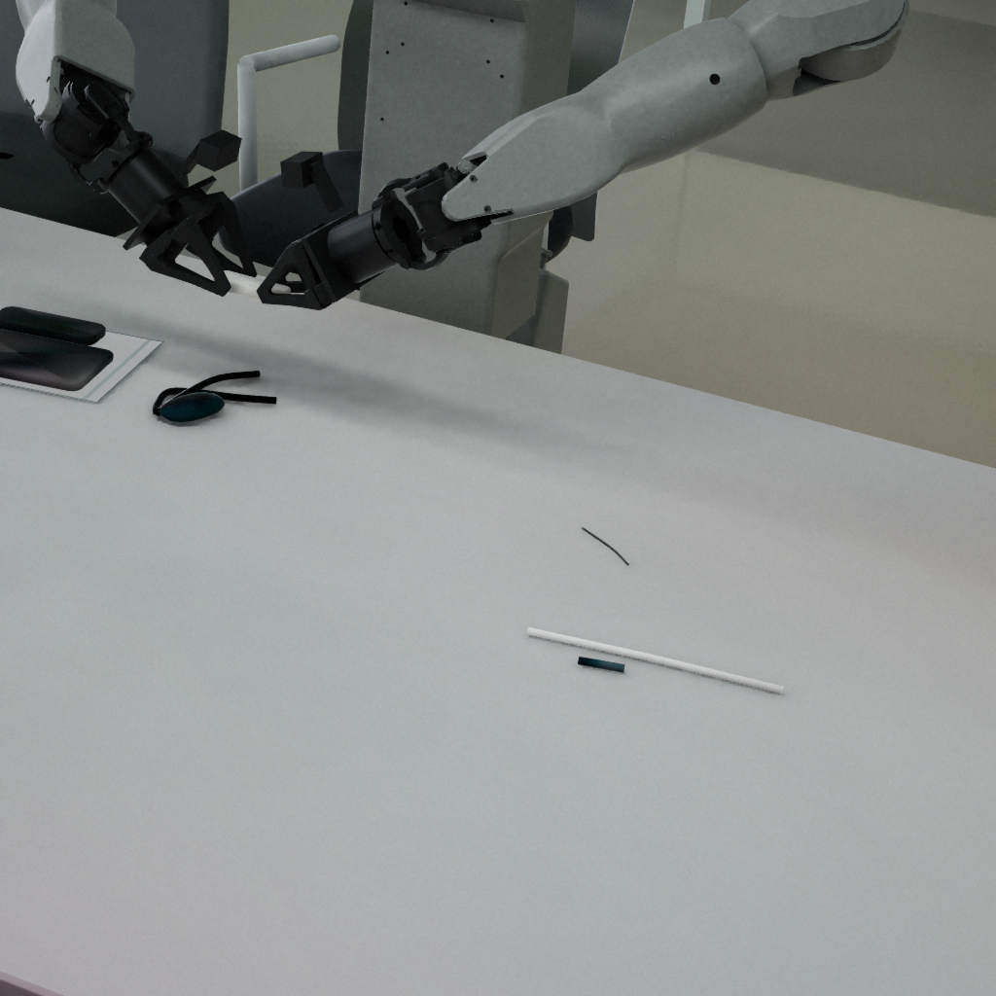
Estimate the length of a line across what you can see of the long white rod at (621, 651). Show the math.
Actual size ≈ 21.7 cm
Opposite edges: (527, 629), (783, 689)
Size in the image = √((783 - 527)² + (689 - 629)²) = 263 px
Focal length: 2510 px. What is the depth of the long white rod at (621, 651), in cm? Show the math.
Depth = focal length · actual size / size in the image = 2510 · 21.7 / 263 = 207.1 cm
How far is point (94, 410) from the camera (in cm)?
240.4
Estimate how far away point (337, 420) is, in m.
2.437
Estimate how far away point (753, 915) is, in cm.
174.8
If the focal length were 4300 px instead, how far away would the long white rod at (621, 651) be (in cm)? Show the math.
Depth = focal length · actual size / size in the image = 4300 · 21.7 / 263 = 354.8 cm
